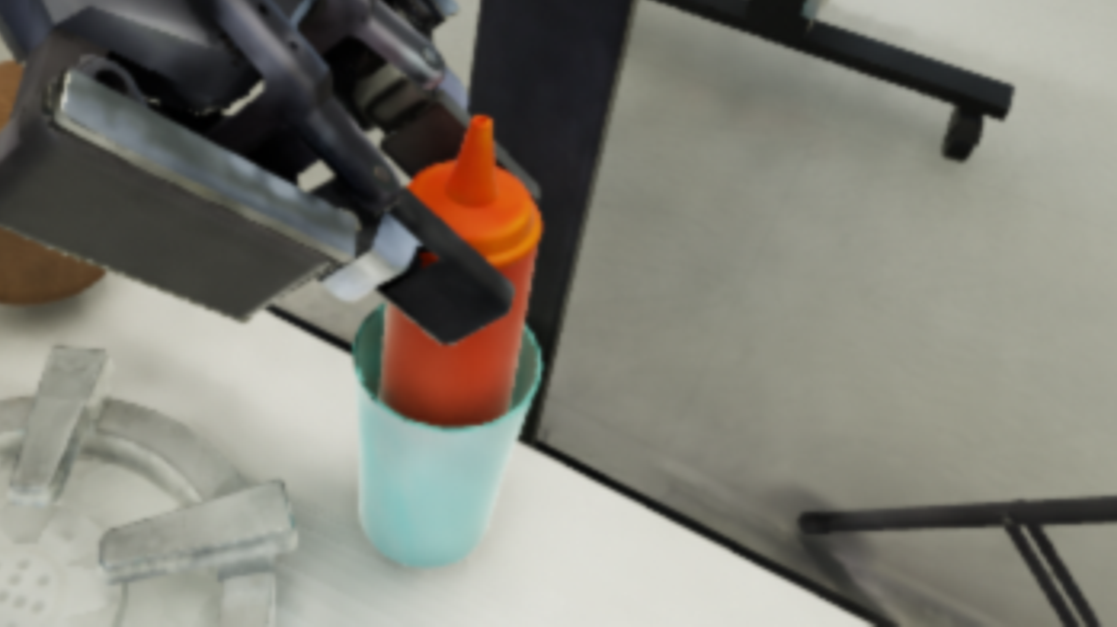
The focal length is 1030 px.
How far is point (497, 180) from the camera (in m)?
0.237
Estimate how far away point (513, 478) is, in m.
0.316
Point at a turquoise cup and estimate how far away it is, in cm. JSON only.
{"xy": [427, 468], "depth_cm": 25.5}
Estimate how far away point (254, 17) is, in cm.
19.2
